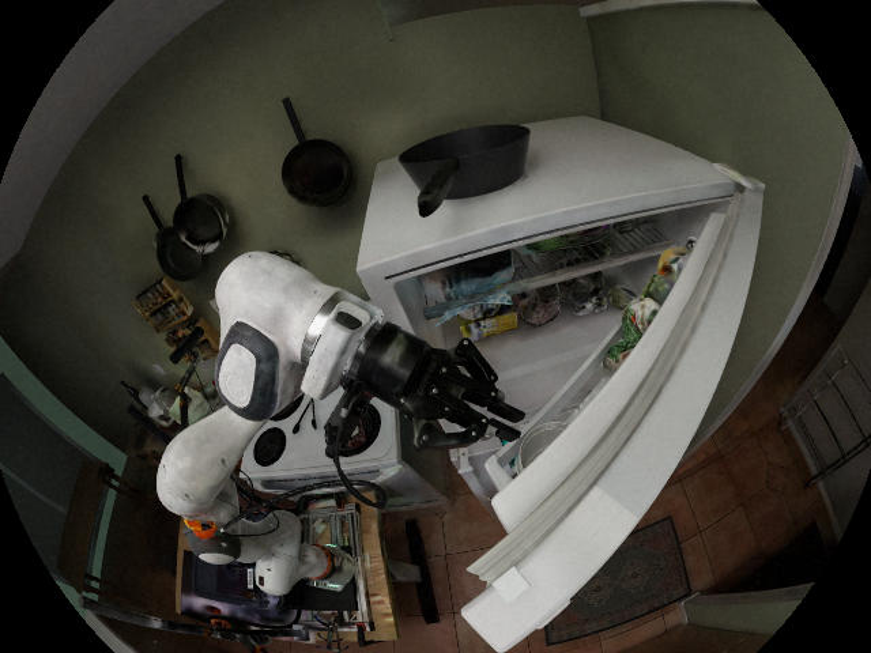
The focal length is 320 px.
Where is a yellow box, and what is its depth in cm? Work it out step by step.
Position in the image: (486, 327)
Edges: (461, 328), (516, 314)
Span in pixels = √((516 − 461)² + (328 − 314)²) = 57 px
True span ≈ 16.8 cm
Depth = focal length × true span ÷ span in pixels = 320 × 16.8 ÷ 57 = 94.3 cm
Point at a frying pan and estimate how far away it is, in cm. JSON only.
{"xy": [486, 170], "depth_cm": 44.6}
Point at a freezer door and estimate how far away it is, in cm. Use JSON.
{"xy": [623, 463], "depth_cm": 16.0}
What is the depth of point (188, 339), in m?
0.903
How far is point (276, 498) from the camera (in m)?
0.383
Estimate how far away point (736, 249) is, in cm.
24.4
